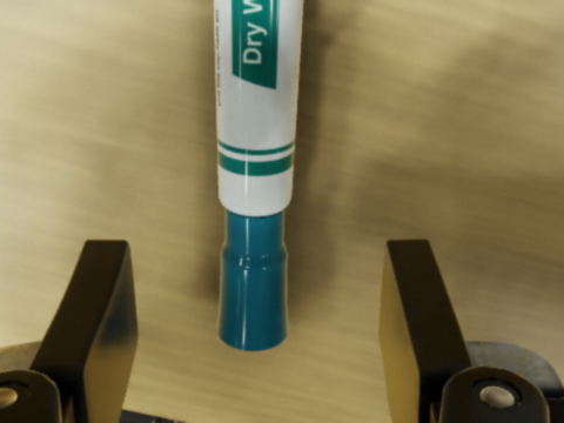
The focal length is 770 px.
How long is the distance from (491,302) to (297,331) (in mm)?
51

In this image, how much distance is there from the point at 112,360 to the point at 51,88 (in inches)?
3.21

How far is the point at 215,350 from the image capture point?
0.683 feet

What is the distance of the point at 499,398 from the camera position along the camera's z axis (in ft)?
0.295

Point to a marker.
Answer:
[243,31]

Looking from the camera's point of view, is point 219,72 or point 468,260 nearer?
point 219,72

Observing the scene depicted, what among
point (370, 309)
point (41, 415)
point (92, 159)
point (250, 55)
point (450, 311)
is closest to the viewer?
point (41, 415)

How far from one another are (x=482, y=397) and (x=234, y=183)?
8.9 centimetres

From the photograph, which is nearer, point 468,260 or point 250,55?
point 250,55

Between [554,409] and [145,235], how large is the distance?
118mm

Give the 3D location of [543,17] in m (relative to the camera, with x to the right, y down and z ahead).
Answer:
(0.057, -0.042, 0.169)

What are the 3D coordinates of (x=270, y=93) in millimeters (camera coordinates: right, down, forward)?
(-2, -24, 157)

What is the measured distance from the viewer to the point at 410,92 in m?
0.176

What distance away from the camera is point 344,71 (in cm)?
17.4

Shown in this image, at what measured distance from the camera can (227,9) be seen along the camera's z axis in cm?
15.1

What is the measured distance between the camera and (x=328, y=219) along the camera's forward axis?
7.51 inches

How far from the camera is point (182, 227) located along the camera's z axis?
0.627 ft

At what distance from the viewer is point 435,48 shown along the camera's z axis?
0.172 meters
